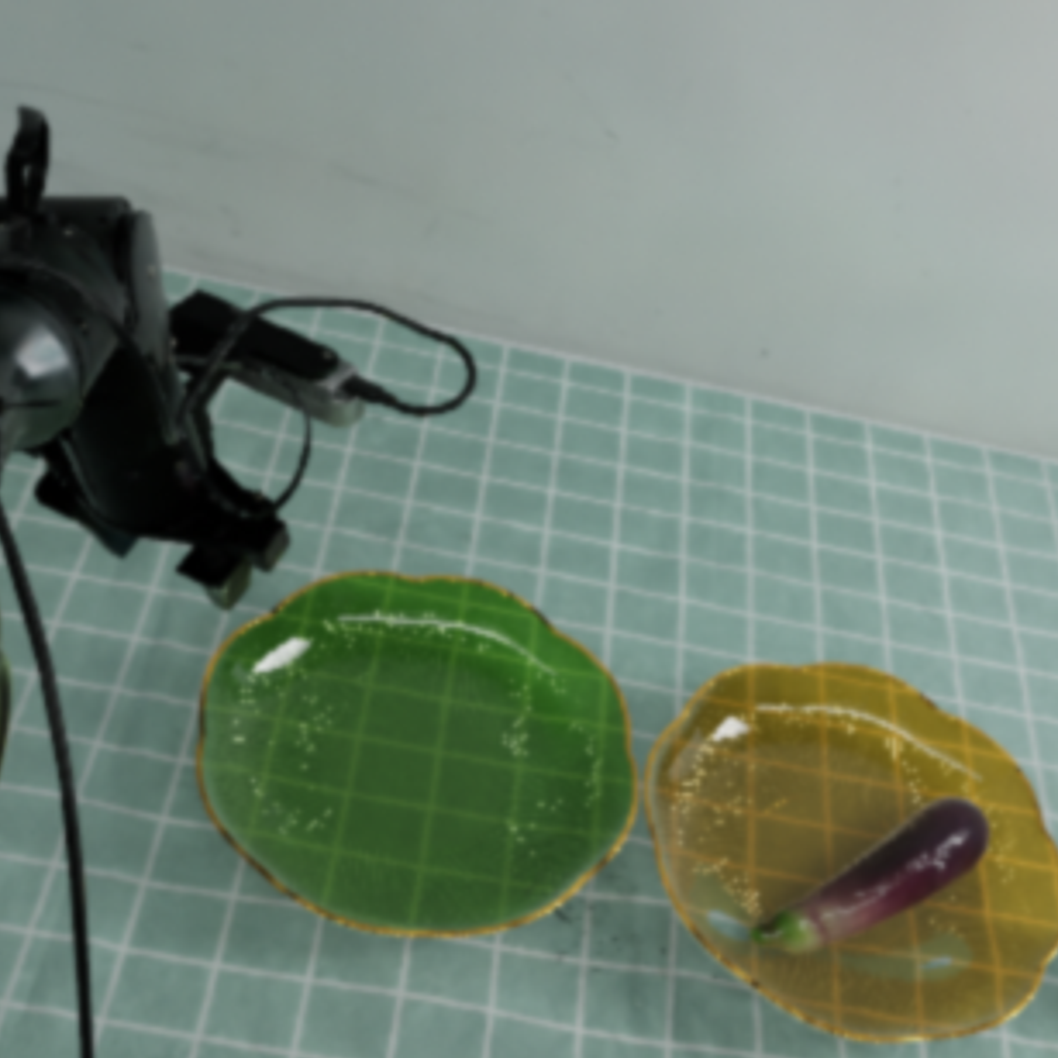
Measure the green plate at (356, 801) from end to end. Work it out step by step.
Physical size ≈ 24.5 cm
Opposite edges: (197, 754), (633, 754)
Size in pixels = 633 - 197 = 436 px
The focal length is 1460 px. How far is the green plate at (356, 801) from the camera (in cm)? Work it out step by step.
Distance = focal length * physical size / size in pixels = 1460 * 24.5 / 436 = 82.0 cm
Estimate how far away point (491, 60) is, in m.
0.95
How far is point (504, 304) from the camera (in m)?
1.09
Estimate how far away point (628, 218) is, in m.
1.03
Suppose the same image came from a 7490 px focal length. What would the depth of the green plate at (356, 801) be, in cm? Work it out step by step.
Distance = focal length * physical size / size in pixels = 7490 * 24.5 / 436 = 420.9 cm
